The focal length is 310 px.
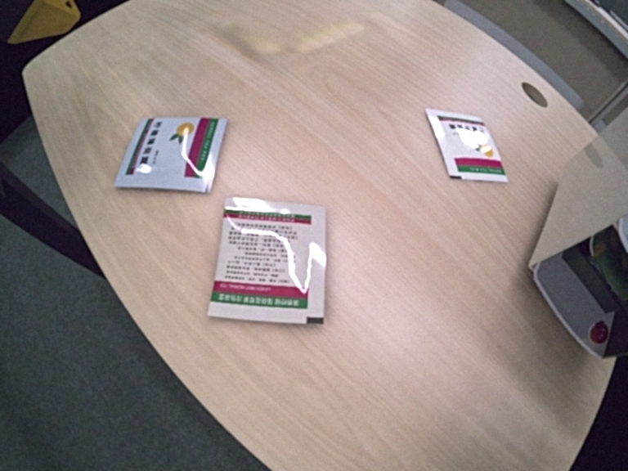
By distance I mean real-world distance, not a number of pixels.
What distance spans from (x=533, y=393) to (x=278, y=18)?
466 millimetres

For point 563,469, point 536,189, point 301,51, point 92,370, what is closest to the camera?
point 563,469

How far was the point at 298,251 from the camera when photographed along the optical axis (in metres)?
0.192

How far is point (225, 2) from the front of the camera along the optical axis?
32.0 centimetres

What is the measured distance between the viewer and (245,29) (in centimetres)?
29.2

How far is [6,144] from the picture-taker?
92.7 cm

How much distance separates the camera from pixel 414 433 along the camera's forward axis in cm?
16.0

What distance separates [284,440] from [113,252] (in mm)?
167

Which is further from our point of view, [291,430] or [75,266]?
[75,266]

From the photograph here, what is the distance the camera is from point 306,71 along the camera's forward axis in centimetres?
26.9

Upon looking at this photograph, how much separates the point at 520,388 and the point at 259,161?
266mm

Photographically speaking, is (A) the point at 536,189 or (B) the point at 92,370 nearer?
(A) the point at 536,189

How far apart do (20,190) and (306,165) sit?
37.7 cm

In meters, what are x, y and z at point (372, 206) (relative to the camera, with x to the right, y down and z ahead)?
(0.042, -0.021, 0.218)

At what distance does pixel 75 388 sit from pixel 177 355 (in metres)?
0.895

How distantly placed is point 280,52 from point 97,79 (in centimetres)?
20.5

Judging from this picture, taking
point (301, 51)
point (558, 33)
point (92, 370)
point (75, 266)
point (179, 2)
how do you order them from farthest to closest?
1. point (558, 33)
2. point (75, 266)
3. point (92, 370)
4. point (179, 2)
5. point (301, 51)

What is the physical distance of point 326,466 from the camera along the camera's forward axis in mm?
148

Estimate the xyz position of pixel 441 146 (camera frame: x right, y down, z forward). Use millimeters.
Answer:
(112, -78, 246)

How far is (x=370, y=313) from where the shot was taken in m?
0.188

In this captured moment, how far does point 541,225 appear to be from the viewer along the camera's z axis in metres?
0.234

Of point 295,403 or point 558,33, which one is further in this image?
point 558,33

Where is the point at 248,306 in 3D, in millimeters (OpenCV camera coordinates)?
(-40, 42, 178)
